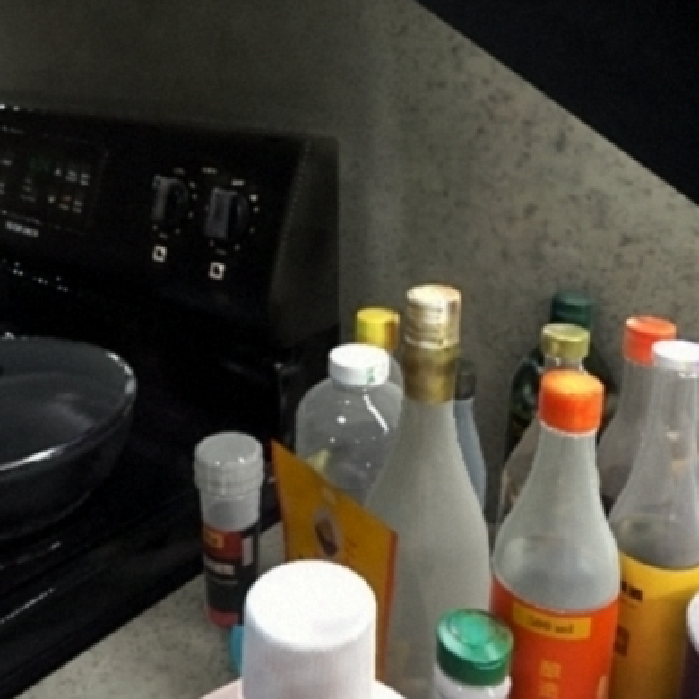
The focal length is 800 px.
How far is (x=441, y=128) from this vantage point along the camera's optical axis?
66.0 cm

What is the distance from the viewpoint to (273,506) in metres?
0.736

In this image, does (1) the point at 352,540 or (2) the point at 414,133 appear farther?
(2) the point at 414,133

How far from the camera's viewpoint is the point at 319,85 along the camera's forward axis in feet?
2.357

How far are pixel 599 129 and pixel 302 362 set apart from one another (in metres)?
0.700

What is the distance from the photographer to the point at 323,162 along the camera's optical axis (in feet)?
2.201

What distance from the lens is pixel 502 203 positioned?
0.649 metres

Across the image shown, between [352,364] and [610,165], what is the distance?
242 millimetres

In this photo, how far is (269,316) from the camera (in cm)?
66.8

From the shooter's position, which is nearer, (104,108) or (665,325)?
(665,325)

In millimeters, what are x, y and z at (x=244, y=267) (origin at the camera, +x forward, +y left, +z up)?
(680, 91, 71)

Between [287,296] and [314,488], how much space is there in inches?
8.54

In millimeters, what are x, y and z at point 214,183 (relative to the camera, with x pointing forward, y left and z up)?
(707, 123, 150)

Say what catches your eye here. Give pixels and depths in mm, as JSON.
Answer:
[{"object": "glass lid", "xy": [33, 402], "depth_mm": 624}, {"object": "sauce bottle", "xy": [567, 649], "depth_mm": 460}]

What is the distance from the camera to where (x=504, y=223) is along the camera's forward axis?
654 millimetres

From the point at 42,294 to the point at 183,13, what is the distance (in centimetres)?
35.7

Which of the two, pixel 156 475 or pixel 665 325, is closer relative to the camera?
pixel 665 325

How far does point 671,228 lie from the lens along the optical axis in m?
0.580
